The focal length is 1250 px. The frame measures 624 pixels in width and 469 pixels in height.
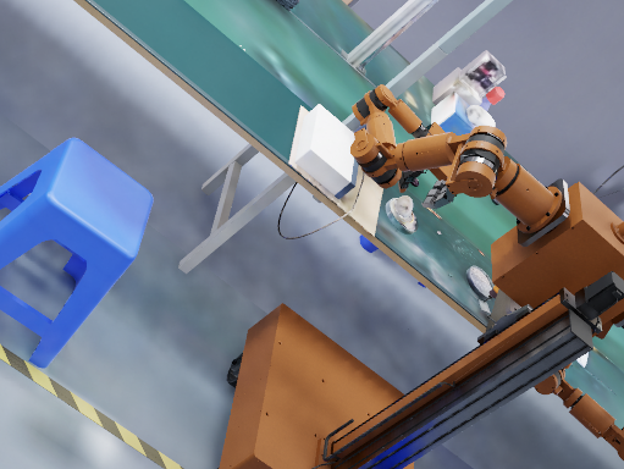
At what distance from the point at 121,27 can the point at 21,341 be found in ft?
2.92

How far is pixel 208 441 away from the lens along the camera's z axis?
3676 mm

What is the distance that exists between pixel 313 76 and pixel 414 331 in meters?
1.43

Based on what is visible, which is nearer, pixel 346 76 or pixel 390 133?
pixel 390 133

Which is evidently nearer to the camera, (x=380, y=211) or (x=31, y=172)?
(x=31, y=172)

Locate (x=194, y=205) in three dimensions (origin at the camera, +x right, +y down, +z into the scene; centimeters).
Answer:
(-40.3, -9.9, 429.5)

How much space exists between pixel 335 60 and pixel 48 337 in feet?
4.25

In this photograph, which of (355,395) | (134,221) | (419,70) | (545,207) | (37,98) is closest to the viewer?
(545,207)

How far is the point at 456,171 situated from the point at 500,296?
0.41m

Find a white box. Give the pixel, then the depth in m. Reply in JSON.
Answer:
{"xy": [318, 153], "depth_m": 3.374}

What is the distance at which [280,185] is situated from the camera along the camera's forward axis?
3789 mm

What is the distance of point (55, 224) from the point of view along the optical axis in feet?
10.19

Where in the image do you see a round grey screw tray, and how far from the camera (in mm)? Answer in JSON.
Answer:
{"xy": [478, 288], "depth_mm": 3742}

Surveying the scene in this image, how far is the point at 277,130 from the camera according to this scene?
3446mm

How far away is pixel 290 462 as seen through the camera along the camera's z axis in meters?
3.36

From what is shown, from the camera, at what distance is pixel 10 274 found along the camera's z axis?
349.0 cm

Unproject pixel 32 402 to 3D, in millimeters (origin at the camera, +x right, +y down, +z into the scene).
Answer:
(-735, 441, 3282)

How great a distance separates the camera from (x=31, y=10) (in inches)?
167.77

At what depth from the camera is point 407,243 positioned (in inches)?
141.91

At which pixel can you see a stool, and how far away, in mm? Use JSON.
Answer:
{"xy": [77, 219], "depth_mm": 3101}
